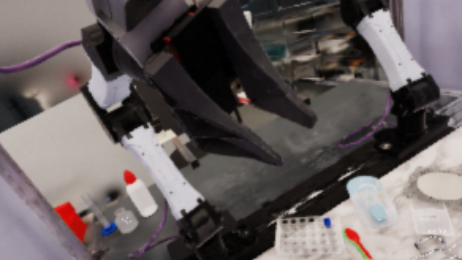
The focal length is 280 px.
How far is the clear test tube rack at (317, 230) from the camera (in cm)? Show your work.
Real size ≈ 13.0 cm
Edge pixels: (275, 238), (341, 233)
Size in pixels = √((341 − 275)² + (238 − 233)²) = 66 px
Distance = focal length × real size ÷ size in pixels = 280 × 13.0 ÷ 66 = 55.2 cm
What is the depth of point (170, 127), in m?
1.904
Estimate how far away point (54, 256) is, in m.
0.668
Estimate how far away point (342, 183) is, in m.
0.711
